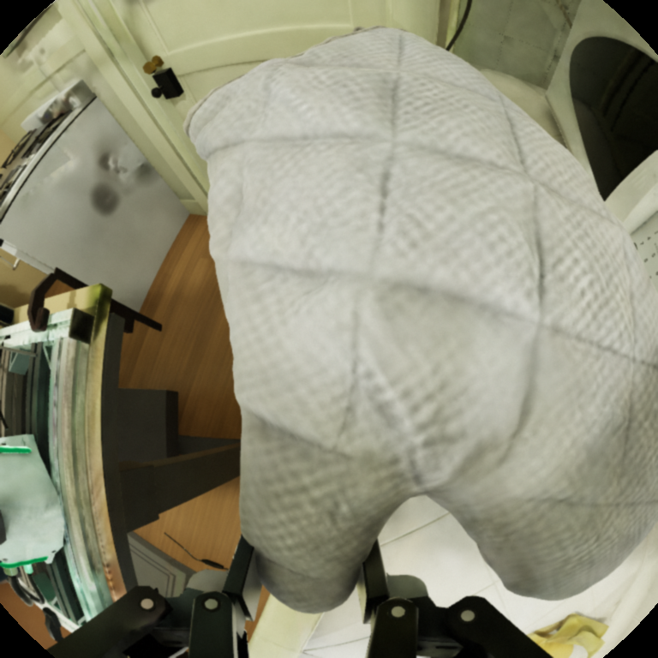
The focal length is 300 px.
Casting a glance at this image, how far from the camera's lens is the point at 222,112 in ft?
0.313

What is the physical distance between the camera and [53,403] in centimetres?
23.9

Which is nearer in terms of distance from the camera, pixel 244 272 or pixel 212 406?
pixel 244 272

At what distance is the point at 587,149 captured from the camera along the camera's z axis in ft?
0.765

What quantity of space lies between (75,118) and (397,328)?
1.341m

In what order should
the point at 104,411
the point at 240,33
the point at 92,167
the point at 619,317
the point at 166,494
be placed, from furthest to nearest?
the point at 92,167, the point at 240,33, the point at 166,494, the point at 104,411, the point at 619,317

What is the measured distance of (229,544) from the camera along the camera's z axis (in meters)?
1.010

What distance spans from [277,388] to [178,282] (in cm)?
151.2

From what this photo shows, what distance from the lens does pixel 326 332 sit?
7.5 centimetres

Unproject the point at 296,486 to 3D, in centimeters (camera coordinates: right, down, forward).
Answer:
(-0.9, 4.4, 7.4)

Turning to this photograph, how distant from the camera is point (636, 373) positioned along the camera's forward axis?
6.0 cm

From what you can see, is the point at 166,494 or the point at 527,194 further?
the point at 166,494

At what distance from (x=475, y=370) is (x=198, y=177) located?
143.7 centimetres

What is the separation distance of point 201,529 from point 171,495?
35.63 inches

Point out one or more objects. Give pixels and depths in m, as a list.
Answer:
- grey oven mitt (399, 235): 0.075 m

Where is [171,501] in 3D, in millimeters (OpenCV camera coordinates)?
(-287, 316, 422)

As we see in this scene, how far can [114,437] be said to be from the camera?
310 millimetres

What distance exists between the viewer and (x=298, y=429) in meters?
0.077
